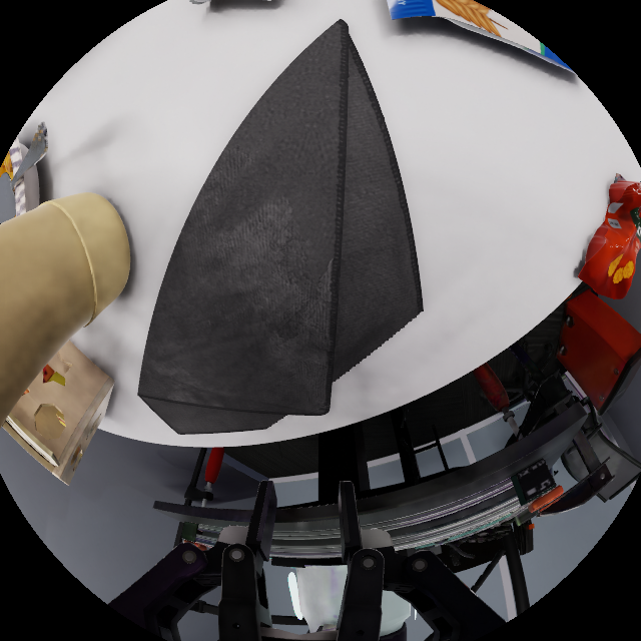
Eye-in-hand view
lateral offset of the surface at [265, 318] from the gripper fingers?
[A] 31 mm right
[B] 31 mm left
B
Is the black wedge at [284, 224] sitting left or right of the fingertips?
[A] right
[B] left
B
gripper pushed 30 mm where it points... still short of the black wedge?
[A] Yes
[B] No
A
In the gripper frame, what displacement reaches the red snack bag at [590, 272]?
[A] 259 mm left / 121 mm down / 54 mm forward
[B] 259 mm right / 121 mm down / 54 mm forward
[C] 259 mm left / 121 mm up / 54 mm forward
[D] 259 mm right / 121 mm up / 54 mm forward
D
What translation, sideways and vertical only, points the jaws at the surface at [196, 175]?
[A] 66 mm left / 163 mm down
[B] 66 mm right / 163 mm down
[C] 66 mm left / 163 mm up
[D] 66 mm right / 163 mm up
C
